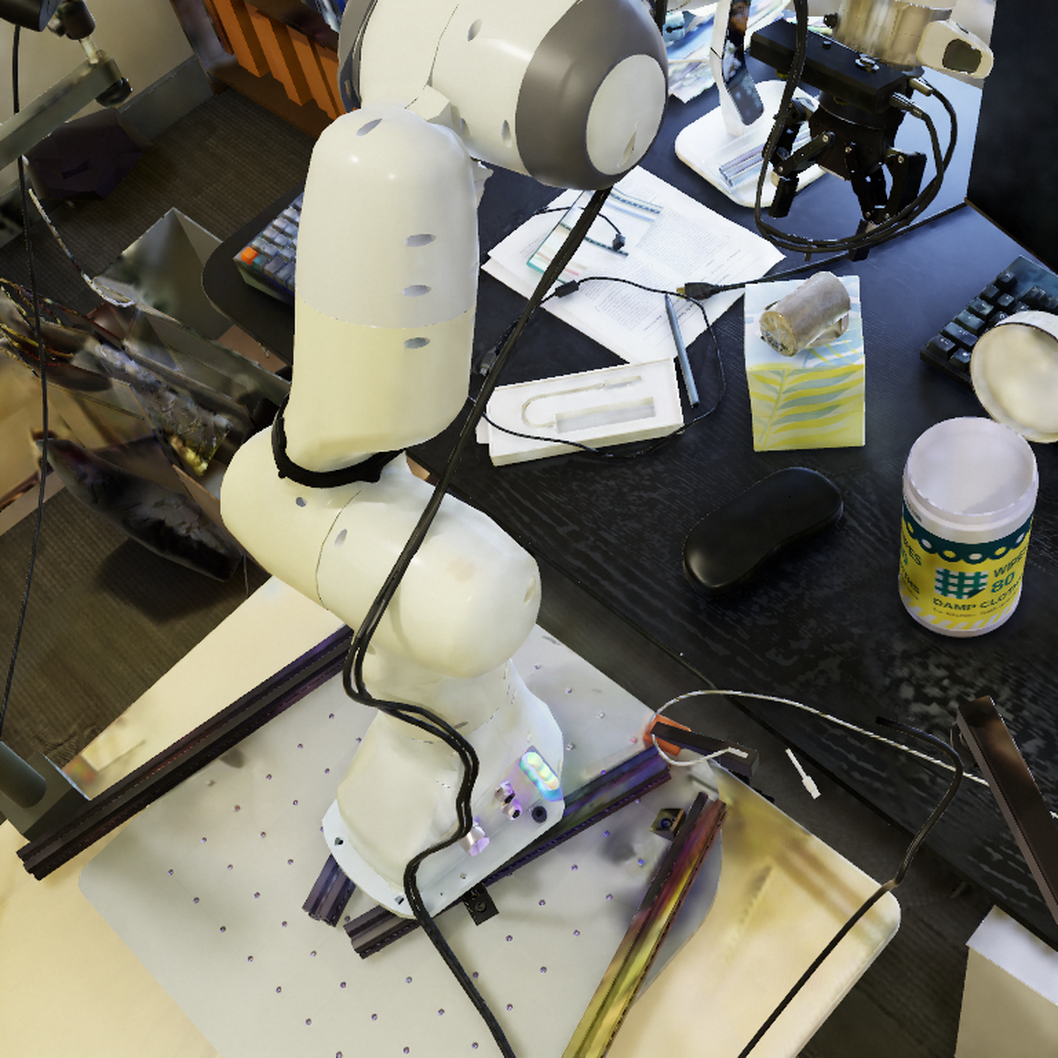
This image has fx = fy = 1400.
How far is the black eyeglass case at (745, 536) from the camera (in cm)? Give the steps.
True size ≈ 17.1 cm
Edge pixels: (686, 577), (830, 480)
Size in the image = √((830 - 686)² + (577 - 480)²) = 174 px
Distance from the camera = focal length × true size / size in the image = 1400 × 17.1 / 174 = 137.6 cm
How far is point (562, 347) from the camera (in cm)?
157.1
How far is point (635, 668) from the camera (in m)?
2.152
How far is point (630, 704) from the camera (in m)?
1.267
